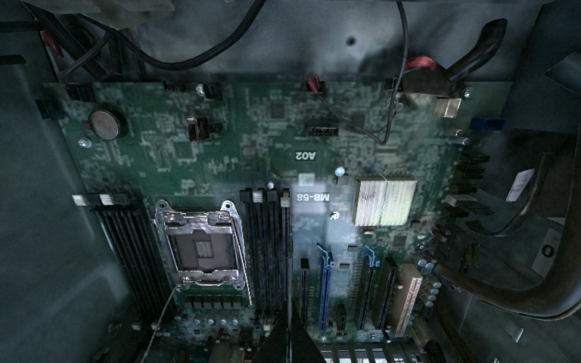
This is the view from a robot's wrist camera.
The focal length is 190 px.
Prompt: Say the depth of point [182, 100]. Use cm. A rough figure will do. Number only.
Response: 14

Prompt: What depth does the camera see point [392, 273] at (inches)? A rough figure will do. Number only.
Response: 7

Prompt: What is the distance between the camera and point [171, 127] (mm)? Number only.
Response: 143

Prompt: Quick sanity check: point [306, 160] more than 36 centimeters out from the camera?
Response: no

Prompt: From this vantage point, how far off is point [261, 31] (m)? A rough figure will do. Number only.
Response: 0.13

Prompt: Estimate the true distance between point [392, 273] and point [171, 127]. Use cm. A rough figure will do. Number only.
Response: 23

